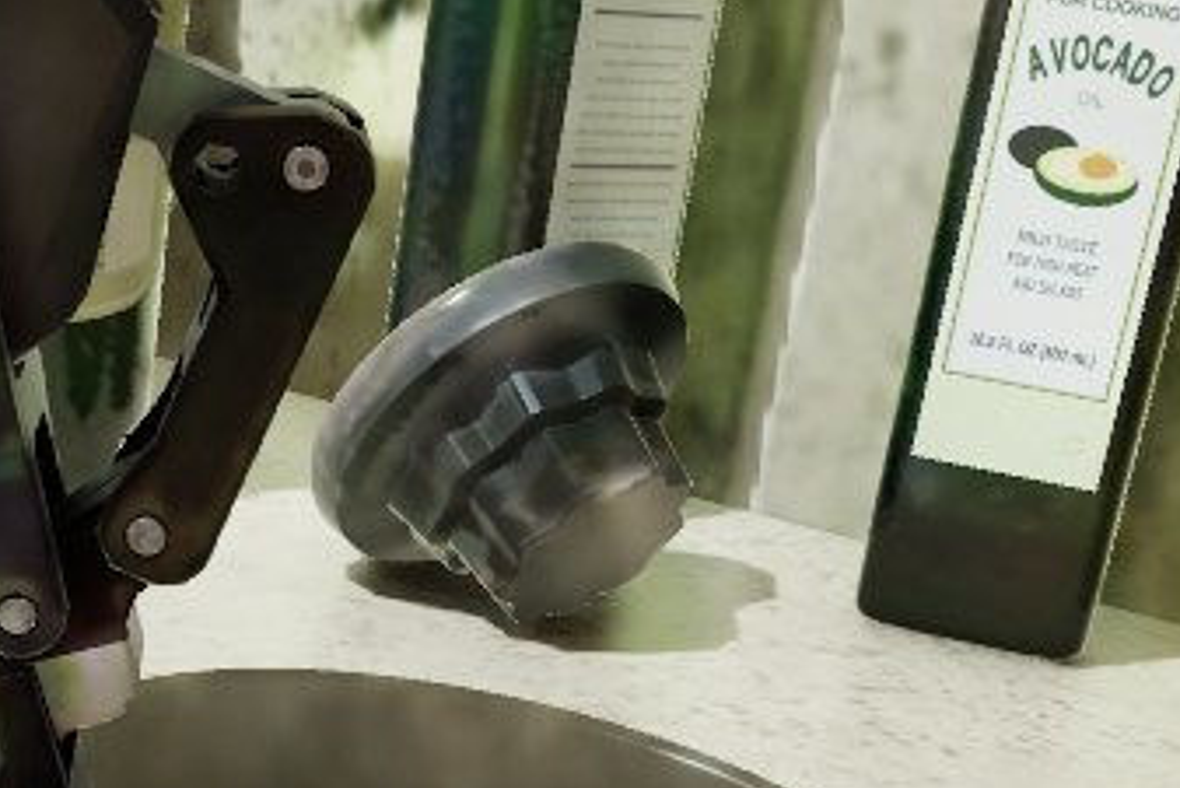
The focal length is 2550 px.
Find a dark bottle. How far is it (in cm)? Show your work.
Location: (1090, 264)
Endpoints: (932, 245), (1172, 305)
Span in pixels = sqrt((1172 - 932)^2 + (305 - 245)^2) = 247 px
Actual span: about 5.3 cm
Distance from the camera = focal length * actual span / span in pixels = 2550 * 5.3 / 247 = 54.7 cm
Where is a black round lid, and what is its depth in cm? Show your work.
Location: (572, 337)
Endpoints: (408, 559), (675, 292)
Span in pixels = sqrt((675 - 408)^2 + (559 - 292)^2) = 378 px
Actual span: about 8.7 cm
Distance from the camera = focal length * actual span / span in pixels = 2550 * 8.7 / 378 = 58.7 cm
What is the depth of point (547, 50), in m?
0.583
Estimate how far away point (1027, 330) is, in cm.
56.1
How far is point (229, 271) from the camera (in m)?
0.293
